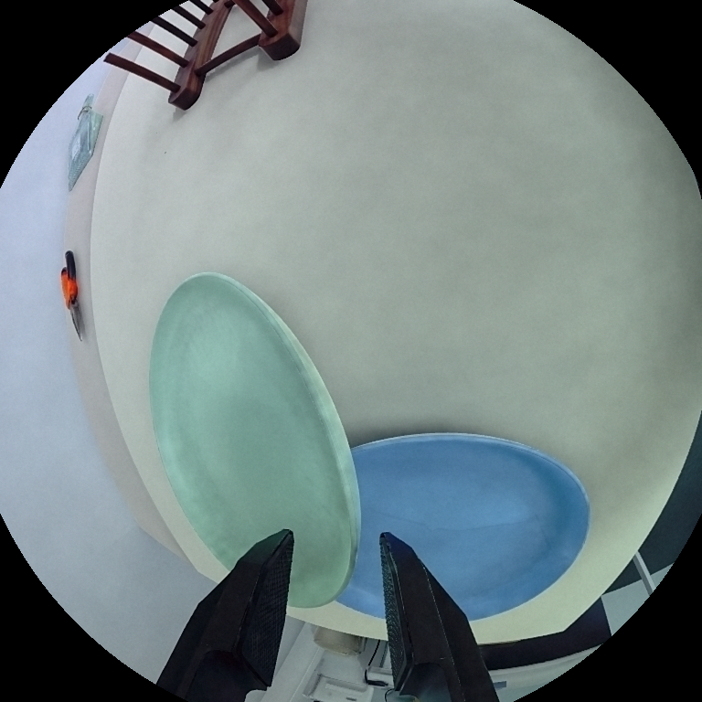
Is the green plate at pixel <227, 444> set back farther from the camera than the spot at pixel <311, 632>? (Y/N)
N
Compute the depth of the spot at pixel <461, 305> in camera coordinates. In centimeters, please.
I'd estimate 11.0 cm.
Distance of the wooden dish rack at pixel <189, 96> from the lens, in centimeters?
Depth: 11.5 cm.
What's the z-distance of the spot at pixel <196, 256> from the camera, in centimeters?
I'd estimate 14.7 cm.
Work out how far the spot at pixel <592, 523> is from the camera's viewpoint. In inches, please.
I'd say 4.0 in.
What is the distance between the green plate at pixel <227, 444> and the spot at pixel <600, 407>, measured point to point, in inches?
Roughly 8.4 in in a straight line.
